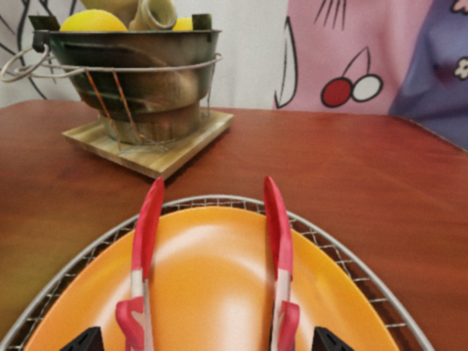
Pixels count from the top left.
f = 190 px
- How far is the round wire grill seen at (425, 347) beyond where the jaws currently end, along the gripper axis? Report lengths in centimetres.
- 1.3 cm
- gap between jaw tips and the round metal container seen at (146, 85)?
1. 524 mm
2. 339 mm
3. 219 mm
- 3
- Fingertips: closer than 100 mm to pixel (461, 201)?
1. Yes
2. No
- 2
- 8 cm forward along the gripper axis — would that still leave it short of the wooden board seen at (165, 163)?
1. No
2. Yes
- 2
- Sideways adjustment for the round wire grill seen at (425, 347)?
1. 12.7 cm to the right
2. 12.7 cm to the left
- 1
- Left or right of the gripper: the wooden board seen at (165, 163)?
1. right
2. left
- 2
